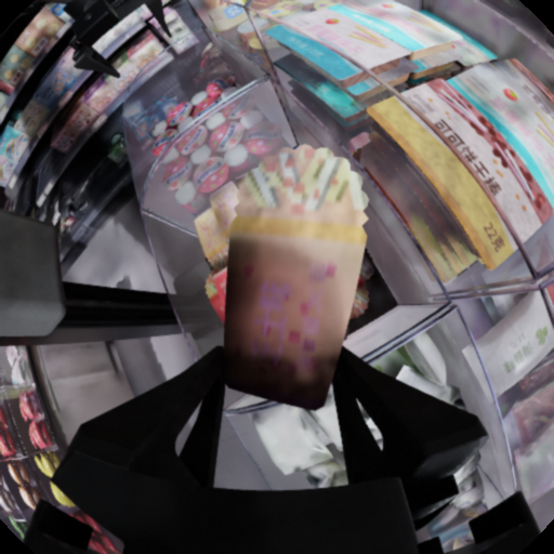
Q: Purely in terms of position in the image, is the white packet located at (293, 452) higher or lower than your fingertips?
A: lower
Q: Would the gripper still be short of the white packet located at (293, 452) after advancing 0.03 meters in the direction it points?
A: yes
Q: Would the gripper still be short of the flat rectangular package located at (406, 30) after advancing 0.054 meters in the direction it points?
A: yes
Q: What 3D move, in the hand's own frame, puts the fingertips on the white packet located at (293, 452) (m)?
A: right by 0.020, then down by 0.218, then forward by 0.058
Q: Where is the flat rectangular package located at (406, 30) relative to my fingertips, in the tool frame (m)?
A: right by 0.113, then up by 0.225, then forward by 0.110
